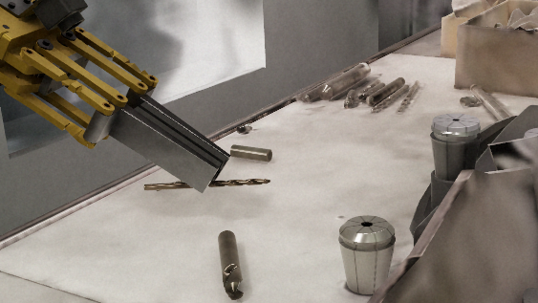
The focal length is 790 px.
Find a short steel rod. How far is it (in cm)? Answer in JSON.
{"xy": [244, 153], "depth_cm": 64.9}
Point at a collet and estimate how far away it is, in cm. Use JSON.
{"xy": [452, 128], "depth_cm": 46.3}
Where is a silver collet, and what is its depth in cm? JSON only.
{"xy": [372, 256], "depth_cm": 42.9}
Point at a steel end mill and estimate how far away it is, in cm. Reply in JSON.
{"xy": [227, 252], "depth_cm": 47.2}
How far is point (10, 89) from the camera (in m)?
0.498
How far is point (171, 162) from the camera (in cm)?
51.7
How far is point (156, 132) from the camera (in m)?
0.510
